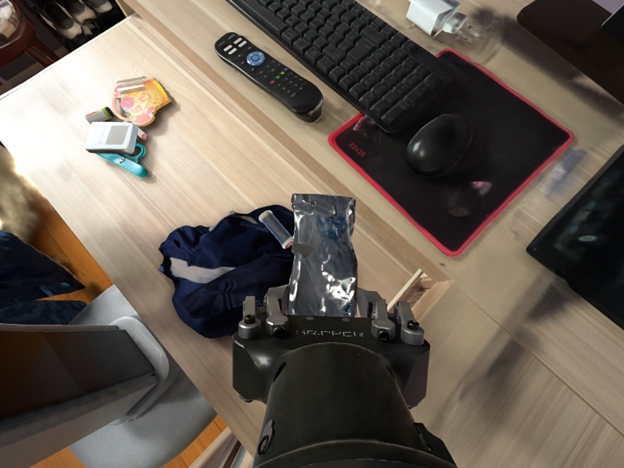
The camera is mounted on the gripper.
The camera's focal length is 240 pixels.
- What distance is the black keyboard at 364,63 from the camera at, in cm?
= 32.2
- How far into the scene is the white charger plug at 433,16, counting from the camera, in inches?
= 13.6
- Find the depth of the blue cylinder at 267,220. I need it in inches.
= 13.1
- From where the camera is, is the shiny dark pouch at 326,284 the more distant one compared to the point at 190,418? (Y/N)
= N
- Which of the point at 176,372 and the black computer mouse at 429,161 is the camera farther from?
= point at 176,372
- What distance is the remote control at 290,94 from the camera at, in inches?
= 12.2
